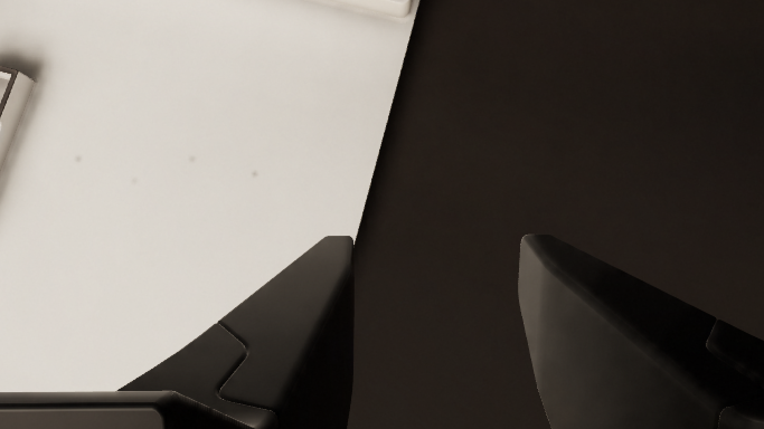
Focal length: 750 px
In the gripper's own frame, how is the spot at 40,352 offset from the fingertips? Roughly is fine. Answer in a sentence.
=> You'd move 10 cm to the left, 8 cm down and 9 cm forward.
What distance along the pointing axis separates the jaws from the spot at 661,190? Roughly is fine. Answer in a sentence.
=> The spot at 661,190 lies ahead of the gripper tips, along the gripper axis, by 12 cm.
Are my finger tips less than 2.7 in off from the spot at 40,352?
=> No
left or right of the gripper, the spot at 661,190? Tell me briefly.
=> Measured against the claw, the spot at 661,190 lies right.
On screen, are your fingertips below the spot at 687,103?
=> Yes.
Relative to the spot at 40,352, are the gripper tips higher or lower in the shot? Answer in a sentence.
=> In the shot, the gripper tips appear higher than the spot at 40,352.
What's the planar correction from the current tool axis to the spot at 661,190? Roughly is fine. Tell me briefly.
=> You'd move 8 cm to the right and 4 cm down.
